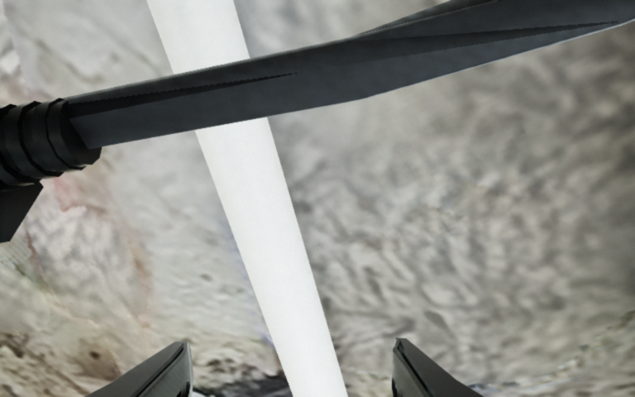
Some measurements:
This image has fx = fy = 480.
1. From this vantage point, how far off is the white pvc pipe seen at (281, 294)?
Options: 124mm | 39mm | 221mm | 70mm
221mm
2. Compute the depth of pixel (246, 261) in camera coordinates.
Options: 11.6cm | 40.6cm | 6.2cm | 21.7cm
21.7cm
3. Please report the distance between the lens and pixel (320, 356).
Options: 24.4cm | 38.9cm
24.4cm
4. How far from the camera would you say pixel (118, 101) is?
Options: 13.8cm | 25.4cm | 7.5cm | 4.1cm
4.1cm
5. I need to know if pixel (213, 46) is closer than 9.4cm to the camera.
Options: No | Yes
No
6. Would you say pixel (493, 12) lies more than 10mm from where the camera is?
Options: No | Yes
Yes
